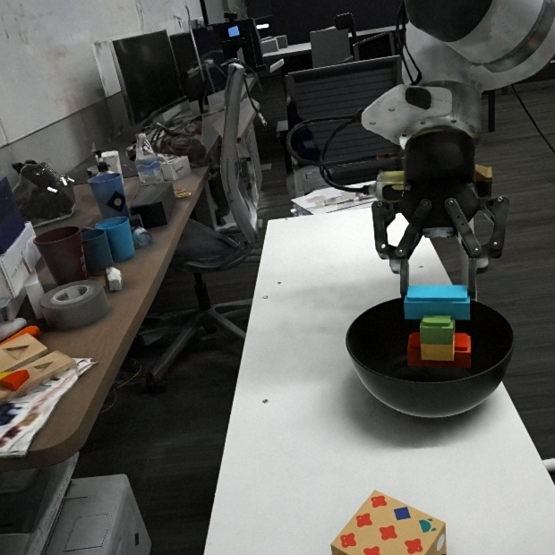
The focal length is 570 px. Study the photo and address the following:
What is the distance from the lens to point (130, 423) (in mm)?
2036

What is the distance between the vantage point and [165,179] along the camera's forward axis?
197.8 cm

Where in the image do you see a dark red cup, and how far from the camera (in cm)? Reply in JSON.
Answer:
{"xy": [54, 251], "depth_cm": 111.6}

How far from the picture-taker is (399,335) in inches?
26.25

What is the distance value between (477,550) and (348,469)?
0.13 m

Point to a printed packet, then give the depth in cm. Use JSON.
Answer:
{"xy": [23, 413], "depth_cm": 81.9}

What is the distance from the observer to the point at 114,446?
193.9 cm

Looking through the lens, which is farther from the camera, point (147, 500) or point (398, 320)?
point (147, 500)

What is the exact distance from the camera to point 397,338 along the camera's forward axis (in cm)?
66.5

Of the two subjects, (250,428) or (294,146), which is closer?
(250,428)

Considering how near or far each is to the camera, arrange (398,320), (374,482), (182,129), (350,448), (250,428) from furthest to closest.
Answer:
1. (182,129)
2. (398,320)
3. (250,428)
4. (350,448)
5. (374,482)

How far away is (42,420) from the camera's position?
31.34 inches

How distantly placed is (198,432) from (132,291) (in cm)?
91.9

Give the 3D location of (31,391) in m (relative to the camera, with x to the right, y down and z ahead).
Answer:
(-0.368, 0.171, 0.868)

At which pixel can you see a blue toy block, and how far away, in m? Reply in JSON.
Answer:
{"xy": [423, 302], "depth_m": 0.561}

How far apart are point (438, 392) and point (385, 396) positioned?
55 mm

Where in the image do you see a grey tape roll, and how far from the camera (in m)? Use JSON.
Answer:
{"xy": [58, 312], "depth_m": 1.028}

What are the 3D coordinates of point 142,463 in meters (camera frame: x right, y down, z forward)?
(-0.430, 0.595, 1.838)

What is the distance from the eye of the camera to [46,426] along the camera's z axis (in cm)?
78.7

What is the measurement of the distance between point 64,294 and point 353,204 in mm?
894

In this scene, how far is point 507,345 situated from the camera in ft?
1.89
